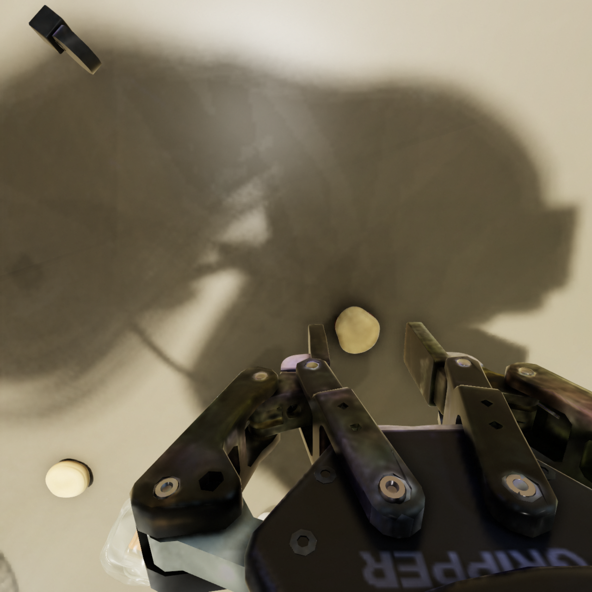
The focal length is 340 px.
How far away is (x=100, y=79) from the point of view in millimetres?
152

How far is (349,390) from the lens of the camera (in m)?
0.100

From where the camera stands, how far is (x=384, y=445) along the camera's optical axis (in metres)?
0.079

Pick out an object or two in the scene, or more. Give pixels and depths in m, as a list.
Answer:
- yellow candy (353, 326): 0.174 m

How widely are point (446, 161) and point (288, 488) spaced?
0.213m

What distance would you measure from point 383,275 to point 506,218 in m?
0.065

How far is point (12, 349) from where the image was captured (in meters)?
0.195

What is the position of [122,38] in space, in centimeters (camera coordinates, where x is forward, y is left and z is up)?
(14.7, 7.5, 11.1)

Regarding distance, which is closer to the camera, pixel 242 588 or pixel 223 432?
pixel 242 588

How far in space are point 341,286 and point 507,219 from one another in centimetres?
8.7

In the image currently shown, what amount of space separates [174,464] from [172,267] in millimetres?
117

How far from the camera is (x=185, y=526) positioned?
0.072 meters

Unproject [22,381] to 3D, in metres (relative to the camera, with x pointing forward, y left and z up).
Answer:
(0.202, 0.162, -0.051)

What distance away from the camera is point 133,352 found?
19.4 centimetres

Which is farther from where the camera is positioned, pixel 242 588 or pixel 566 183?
pixel 566 183

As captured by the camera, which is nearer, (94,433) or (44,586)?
(94,433)

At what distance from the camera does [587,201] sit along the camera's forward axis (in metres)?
0.163

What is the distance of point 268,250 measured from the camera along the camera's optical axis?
0.571ft
